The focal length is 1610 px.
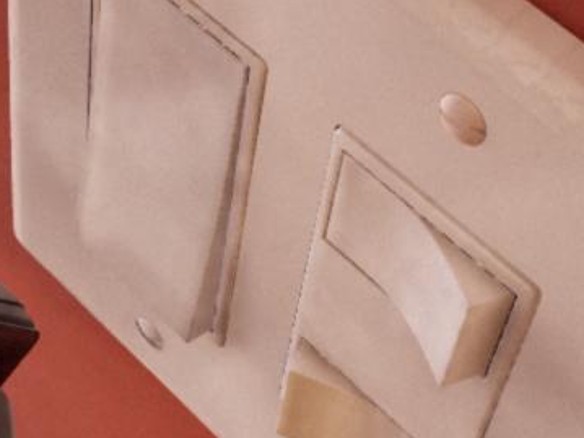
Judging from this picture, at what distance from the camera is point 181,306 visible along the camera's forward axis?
24.8 centimetres

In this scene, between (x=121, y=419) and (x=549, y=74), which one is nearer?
(x=549, y=74)

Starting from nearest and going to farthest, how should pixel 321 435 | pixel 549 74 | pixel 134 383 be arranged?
pixel 549 74 < pixel 321 435 < pixel 134 383

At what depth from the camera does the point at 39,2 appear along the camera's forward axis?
240 millimetres

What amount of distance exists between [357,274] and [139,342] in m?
0.075

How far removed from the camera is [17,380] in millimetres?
358

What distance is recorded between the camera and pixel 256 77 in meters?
0.207

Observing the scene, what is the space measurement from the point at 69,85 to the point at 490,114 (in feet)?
0.296

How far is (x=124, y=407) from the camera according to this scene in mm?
321

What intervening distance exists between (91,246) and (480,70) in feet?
0.333

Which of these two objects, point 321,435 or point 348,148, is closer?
point 348,148

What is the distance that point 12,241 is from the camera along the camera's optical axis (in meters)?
0.319

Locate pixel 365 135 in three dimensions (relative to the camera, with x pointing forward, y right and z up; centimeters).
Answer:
(19.7, 0.9, 1.0)

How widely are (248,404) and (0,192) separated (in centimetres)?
7.9

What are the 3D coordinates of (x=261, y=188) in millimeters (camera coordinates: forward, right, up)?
(221, -4, 4)

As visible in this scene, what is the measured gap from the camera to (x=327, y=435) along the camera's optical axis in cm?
23.9

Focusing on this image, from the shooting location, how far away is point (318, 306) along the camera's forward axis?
22.6 cm

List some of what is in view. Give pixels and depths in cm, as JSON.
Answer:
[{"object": "light switch", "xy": [451, 321], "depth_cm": 19.5}]
